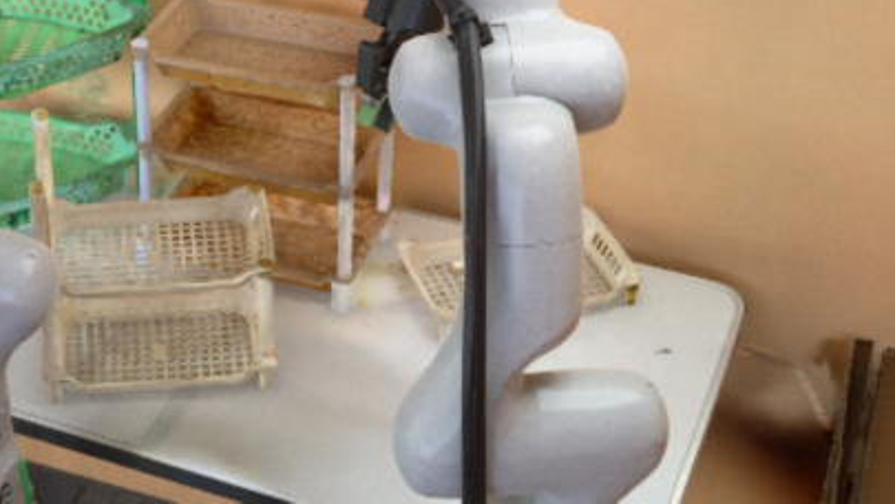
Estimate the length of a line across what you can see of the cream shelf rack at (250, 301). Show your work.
Physical span ≈ 27.6 cm
Opposite edges: (42, 347), (271, 330)
Apparent span = √((271 - 42)² + (347 - 330)²) = 230 px
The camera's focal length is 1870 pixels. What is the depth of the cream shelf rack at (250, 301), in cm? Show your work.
Distance from the camera = focal length × physical span / apparent span = 1870 × 27.6 / 230 = 224.4 cm
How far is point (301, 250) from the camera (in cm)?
254.3
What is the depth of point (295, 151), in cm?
250.1
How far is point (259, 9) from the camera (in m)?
2.465
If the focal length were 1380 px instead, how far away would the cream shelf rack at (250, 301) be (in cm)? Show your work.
Distance from the camera = focal length × physical span / apparent span = 1380 × 27.6 / 230 = 165.6 cm
